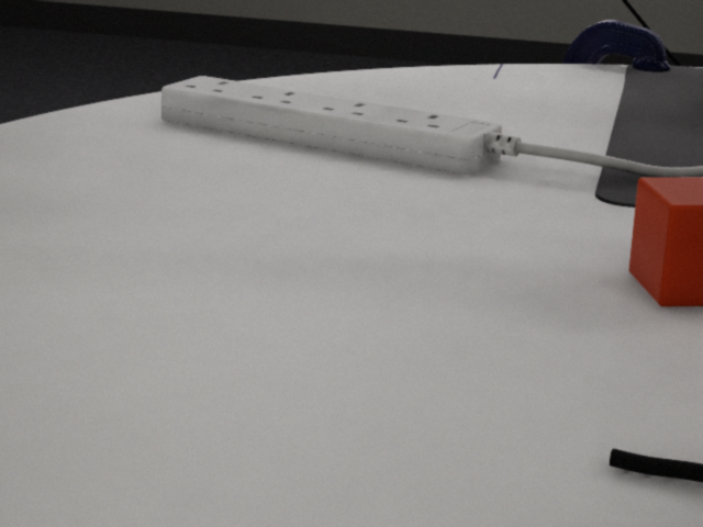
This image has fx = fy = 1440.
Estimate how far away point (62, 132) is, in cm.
94.9
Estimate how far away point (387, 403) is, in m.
0.57
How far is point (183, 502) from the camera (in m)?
0.48
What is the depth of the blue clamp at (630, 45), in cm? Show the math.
Actual span ≈ 7.8 cm
Endpoints: (574, 40), (665, 49)
Span in pixels = √((665 − 574)² + (49 − 40)²) = 91 px
Depth = focal length × actual span ÷ span in pixels = 1440 × 7.8 ÷ 91 = 123.4 cm
